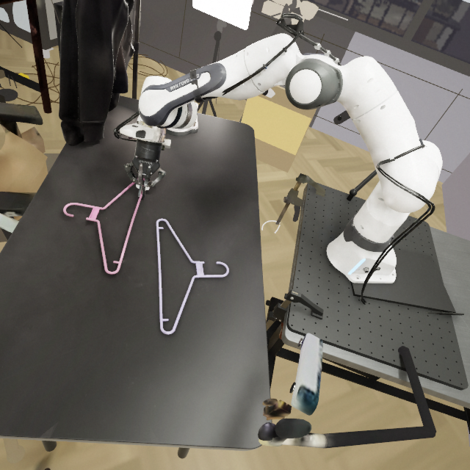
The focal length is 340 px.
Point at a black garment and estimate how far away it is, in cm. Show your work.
Location: (92, 34)
Edge pixels: (59, 72), (126, 73)
Size in pixels = √((126 - 59)² + (73 - 72)²) = 67 px
Physical size ≈ 21.9 cm
Distance = focal length · physical size / size in pixels = 340 · 21.9 / 67 = 111.1 cm
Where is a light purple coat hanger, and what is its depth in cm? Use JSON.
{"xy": [200, 264], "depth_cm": 100.4}
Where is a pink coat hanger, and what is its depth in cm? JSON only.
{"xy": [92, 217], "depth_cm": 100.1}
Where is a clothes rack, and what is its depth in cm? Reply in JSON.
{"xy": [136, 56], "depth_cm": 181.0}
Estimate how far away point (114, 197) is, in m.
1.105
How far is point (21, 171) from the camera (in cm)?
130.8
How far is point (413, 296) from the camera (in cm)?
103.0
